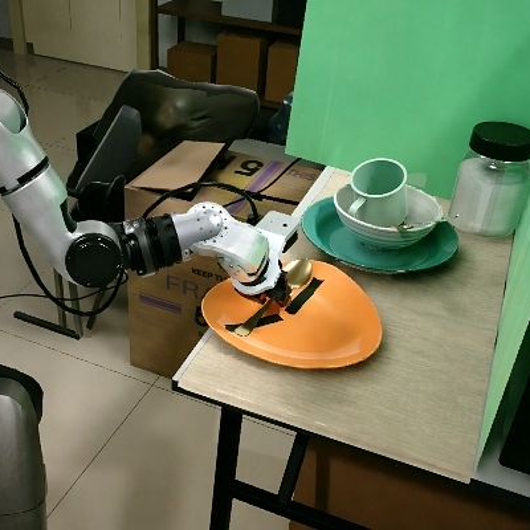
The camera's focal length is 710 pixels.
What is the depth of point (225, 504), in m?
1.03
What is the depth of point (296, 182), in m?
1.75
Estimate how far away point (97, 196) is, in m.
1.95
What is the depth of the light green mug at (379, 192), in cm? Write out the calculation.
True size ≈ 8.5 cm
Opposite edges: (352, 190), (406, 194)
Apparent size = √((406 − 352)² + (194 − 190)²) = 54 px
Depth = focal length × true size ÷ apparent size = 710 × 8.5 ÷ 54 = 111.8 cm
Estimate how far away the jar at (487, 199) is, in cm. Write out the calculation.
True size ≈ 13.4 cm
Opposite edges: (478, 237), (497, 160)
Apparent size = √((497 − 478)² + (237 − 160)²) = 79 px
Depth = focal length × true size ÷ apparent size = 710 × 13.4 ÷ 79 = 120.4 cm
